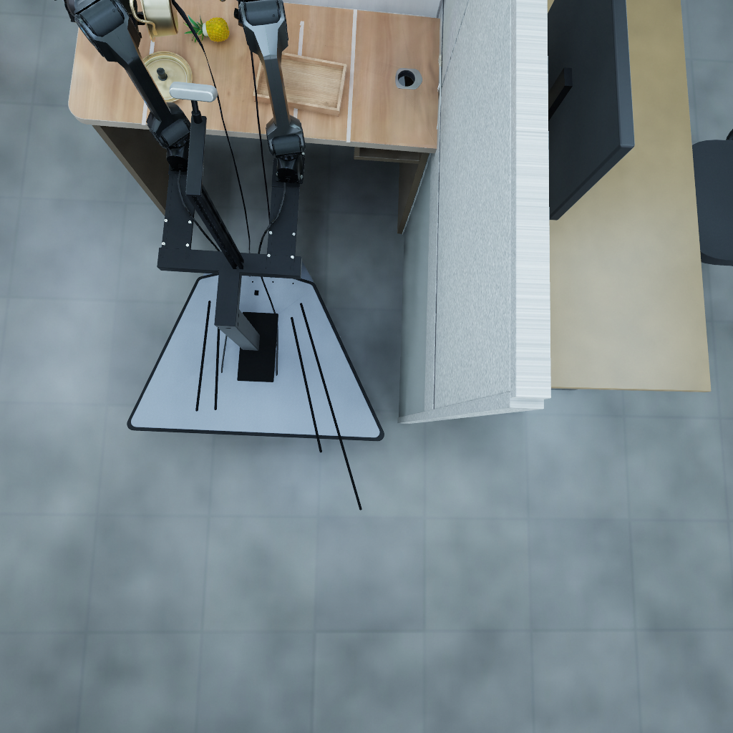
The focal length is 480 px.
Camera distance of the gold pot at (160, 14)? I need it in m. 1.21 m
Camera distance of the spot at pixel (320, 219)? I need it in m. 2.19 m
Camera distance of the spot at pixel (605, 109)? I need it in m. 1.04 m
